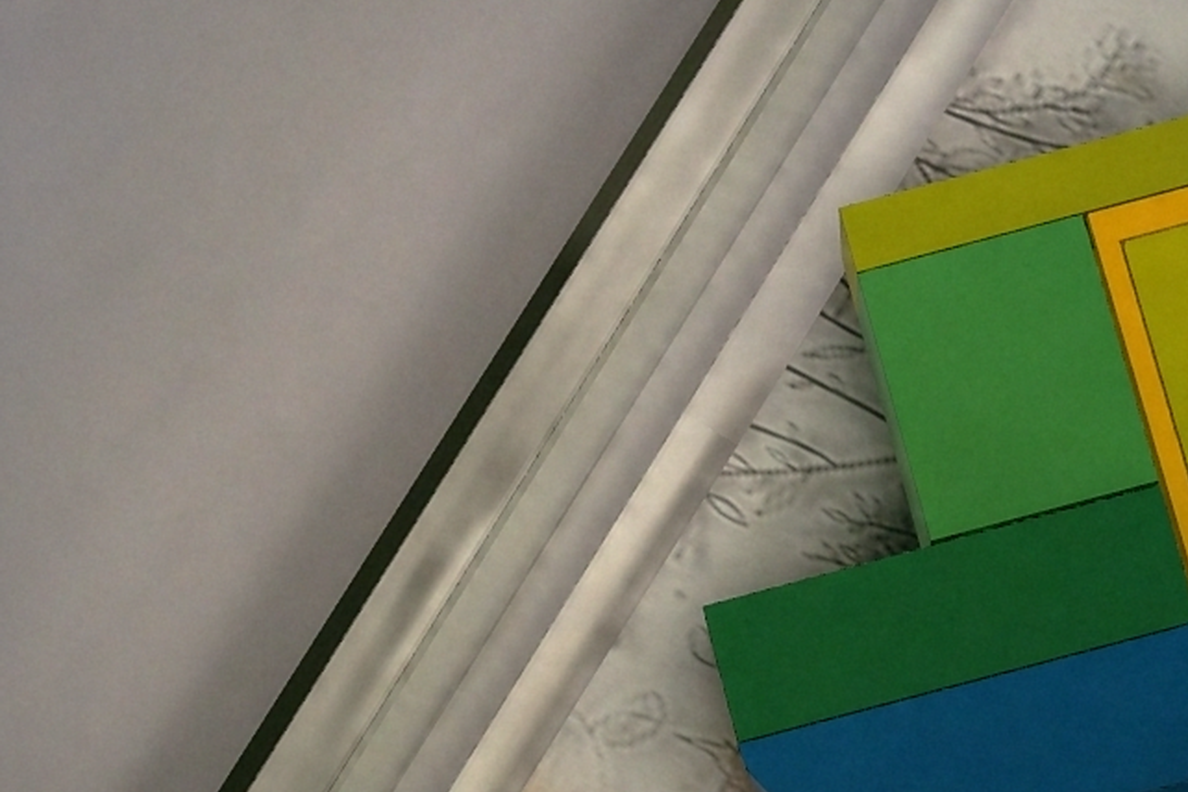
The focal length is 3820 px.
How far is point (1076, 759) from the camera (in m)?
0.508
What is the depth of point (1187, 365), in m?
0.517
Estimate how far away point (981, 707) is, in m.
0.510
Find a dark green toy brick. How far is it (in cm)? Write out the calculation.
Location: (776, 668)
Opposite edges: (719, 675), (1179, 553)
Size in the image = √((1179 − 719)² + (675 − 553)²) = 476 px
True size ≈ 6.4 cm
Distance from the camera = focal length × true size ÷ size in the image = 3820 × 6.4 ÷ 476 = 51.4 cm
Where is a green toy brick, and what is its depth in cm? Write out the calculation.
Location: (972, 402)
Opposite edges: (884, 413), (1121, 348)
Size in the image = √((1121 − 884)² + (413 − 348)²) = 246 px
True size ≈ 3.3 cm
Distance from the camera = focal length × true size ÷ size in the image = 3820 × 3.3 ÷ 246 = 51.2 cm
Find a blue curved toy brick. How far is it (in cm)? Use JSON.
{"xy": [1055, 770], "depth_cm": 50.8}
